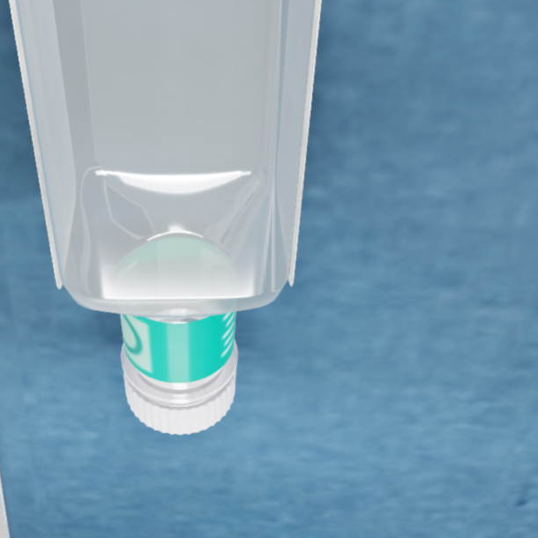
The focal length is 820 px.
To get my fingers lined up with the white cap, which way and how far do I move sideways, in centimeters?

left: 1.0

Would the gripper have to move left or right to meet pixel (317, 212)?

right

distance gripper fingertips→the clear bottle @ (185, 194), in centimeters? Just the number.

7.4

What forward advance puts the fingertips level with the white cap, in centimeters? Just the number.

7.9

